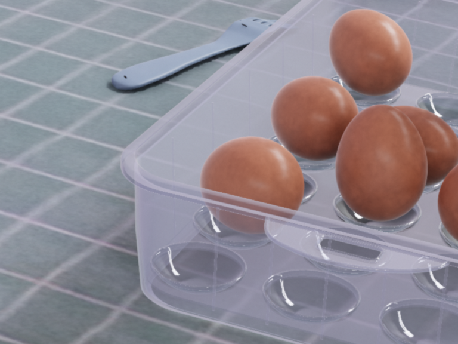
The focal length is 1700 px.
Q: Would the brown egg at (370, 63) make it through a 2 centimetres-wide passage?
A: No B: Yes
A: A: No
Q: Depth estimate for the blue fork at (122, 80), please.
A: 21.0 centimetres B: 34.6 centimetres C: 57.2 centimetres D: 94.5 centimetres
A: D: 94.5 centimetres
